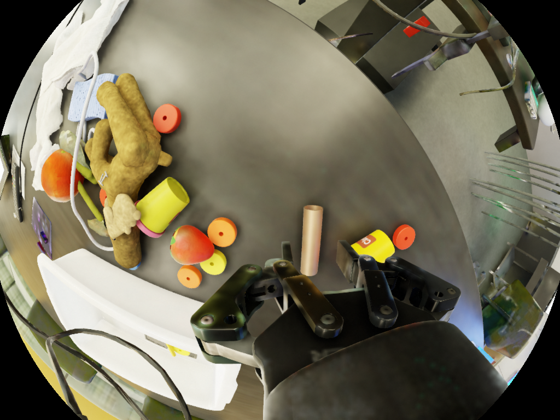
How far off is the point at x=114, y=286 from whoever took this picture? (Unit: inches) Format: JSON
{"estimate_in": 7.9}
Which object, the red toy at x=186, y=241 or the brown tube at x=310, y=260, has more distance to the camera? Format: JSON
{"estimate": "brown tube"}
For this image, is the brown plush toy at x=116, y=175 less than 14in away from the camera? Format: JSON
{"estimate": true}
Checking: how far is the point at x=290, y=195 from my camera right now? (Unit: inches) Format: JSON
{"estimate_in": 8.7}
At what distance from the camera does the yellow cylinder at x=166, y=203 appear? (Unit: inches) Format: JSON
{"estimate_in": 7.1}
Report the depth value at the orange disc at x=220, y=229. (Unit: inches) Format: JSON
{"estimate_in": 8.6}
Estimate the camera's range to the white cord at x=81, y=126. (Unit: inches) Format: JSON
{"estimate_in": 5.2}
